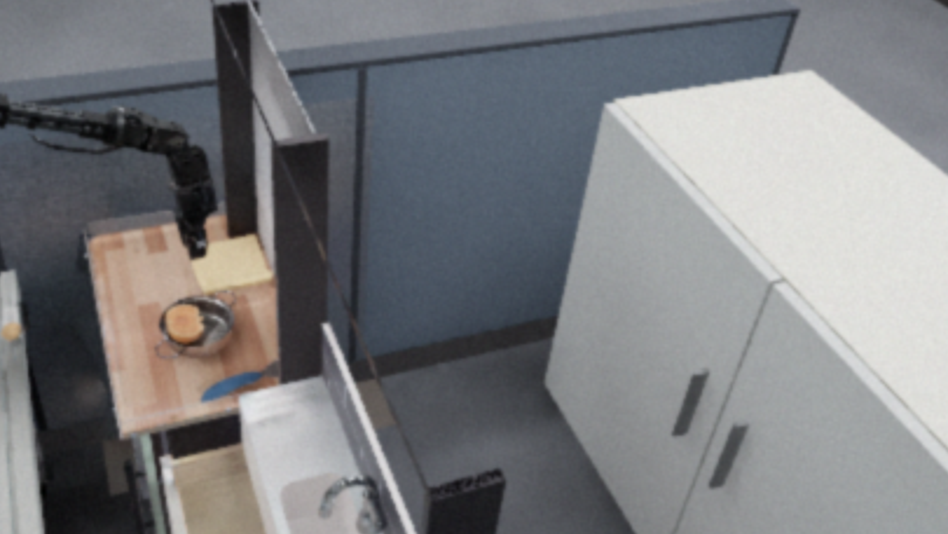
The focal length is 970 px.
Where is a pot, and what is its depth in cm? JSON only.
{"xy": [202, 345], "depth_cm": 132.4}
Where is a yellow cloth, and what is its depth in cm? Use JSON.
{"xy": [239, 254], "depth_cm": 147.0}
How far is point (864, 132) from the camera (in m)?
1.539
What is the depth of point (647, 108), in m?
1.546
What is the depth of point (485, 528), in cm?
74.4
